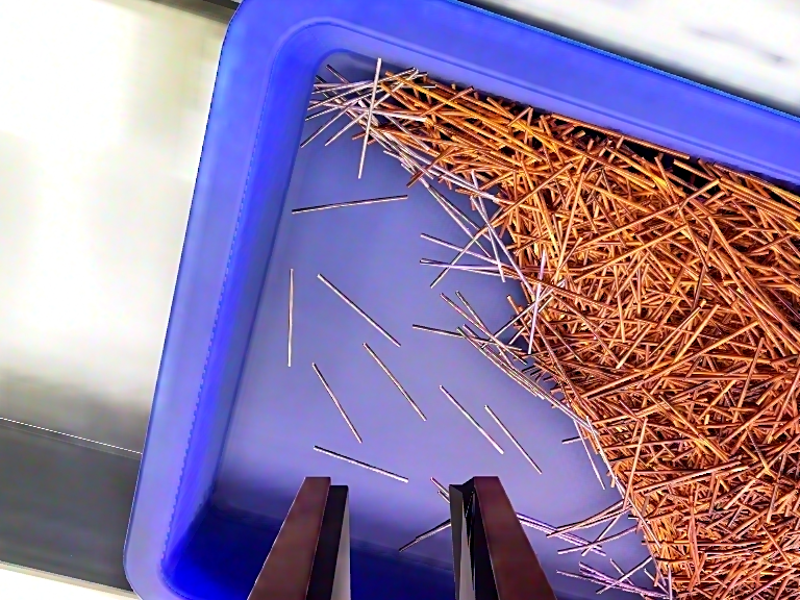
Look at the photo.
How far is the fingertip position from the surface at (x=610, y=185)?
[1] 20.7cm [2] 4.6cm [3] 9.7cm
3
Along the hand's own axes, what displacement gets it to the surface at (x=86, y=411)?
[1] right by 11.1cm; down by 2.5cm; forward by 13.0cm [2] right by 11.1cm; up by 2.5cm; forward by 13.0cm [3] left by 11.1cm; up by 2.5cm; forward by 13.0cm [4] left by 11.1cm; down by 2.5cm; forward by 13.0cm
4
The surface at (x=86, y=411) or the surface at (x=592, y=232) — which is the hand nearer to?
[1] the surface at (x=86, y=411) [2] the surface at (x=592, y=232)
2
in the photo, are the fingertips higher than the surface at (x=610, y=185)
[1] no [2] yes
1
